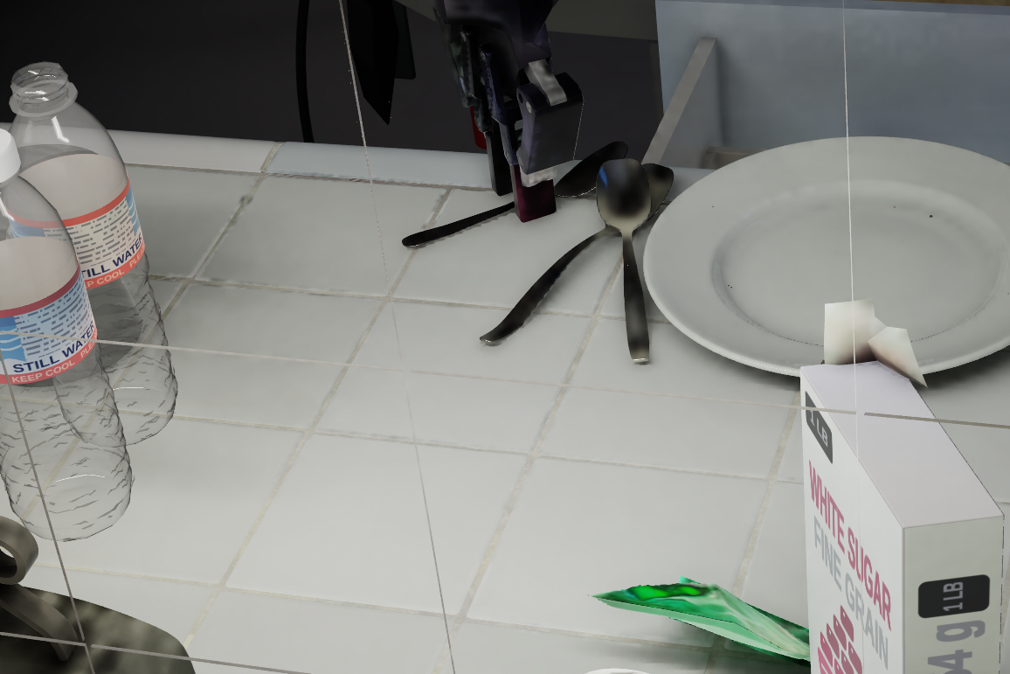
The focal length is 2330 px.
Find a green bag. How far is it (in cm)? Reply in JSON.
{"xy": [715, 608], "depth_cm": 92.5}
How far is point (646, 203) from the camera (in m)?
1.23
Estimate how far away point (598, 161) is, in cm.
126.7
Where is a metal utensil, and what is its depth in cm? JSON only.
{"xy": [522, 309], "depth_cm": 116.7}
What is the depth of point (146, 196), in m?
1.30
